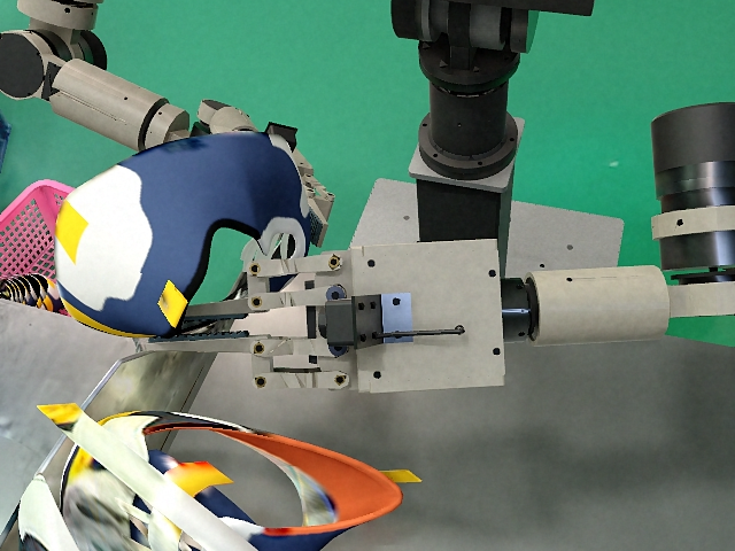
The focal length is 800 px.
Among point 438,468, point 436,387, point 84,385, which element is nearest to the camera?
point 436,387

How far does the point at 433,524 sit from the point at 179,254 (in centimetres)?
43.5

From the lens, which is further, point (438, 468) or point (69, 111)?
point (69, 111)

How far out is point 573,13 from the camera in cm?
77.2

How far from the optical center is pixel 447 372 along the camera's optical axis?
17.15 inches

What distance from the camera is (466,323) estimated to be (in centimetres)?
43.6

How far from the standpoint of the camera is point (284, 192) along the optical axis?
0.532 metres

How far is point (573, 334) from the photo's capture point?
442mm

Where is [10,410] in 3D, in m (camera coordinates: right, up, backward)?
(-0.374, -0.142, -0.834)

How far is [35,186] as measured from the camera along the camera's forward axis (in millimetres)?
1941

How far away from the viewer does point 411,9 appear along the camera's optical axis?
887 mm

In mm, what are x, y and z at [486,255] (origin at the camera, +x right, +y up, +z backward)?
(65, 11, -437)

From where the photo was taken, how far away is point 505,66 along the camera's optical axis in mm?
932

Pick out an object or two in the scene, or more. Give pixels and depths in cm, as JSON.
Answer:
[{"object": "pink plastic basket", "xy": [47, 202], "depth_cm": 197.9}, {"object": "orange lined shoe", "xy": [105, 501], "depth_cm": 63.1}]

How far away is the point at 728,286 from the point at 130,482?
1.480 feet

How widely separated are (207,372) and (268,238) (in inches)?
15.39

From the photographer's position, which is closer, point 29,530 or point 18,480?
point 29,530

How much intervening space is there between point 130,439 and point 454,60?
0.560 meters
